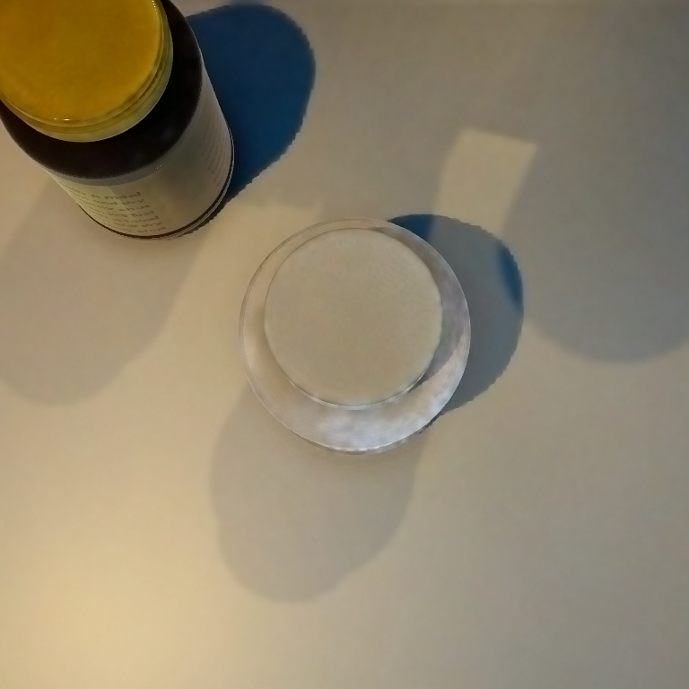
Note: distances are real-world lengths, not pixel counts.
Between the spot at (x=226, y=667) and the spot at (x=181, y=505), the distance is 47 millimeters.
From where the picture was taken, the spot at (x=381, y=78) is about 383 millimeters away.
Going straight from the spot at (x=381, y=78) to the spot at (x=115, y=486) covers 144 millimeters.
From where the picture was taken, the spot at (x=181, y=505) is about 370 millimeters away.
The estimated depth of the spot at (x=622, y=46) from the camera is 383 millimeters.
